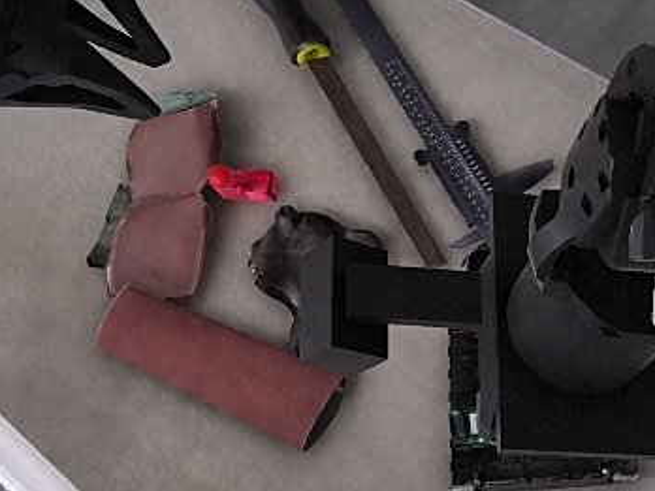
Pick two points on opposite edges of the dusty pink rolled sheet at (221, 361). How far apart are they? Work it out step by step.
True size ≈ 4.3 cm
Edge pixels: (205, 401), (235, 329)
Apparent size = √((235 − 205)² + (401 − 329)²) = 78 px
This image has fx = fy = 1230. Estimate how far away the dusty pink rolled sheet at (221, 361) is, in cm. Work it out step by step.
Distance = focal length × true size / apparent size = 1230 × 4.3 / 78 = 67.8 cm
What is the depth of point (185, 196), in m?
0.71
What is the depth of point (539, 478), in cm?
60.6
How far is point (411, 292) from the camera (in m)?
0.44
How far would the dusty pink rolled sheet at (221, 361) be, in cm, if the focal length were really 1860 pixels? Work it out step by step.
Distance = focal length × true size / apparent size = 1860 × 4.3 / 78 = 102.5 cm
